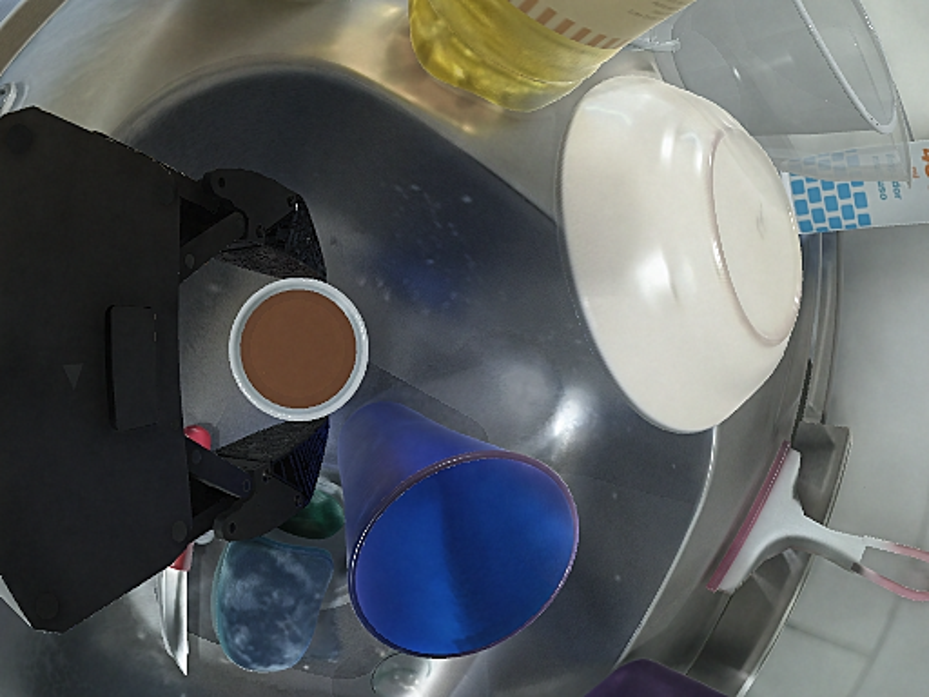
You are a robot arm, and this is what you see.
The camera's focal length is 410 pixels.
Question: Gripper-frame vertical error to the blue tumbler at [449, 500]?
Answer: Jog 83 millimeters down.

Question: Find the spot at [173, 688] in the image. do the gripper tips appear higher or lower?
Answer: In the image, the gripper tips appear higher than the spot at [173, 688].

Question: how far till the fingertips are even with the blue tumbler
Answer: The blue tumbler: 21 millimeters.

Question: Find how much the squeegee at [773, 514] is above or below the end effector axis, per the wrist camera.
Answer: Move 115 millimeters down.

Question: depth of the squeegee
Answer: Depth: 214 millimeters.

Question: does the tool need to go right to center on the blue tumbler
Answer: yes

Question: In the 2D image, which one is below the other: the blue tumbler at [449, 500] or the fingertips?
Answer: The blue tumbler at [449, 500] appears below the fingertips in the 2D image.

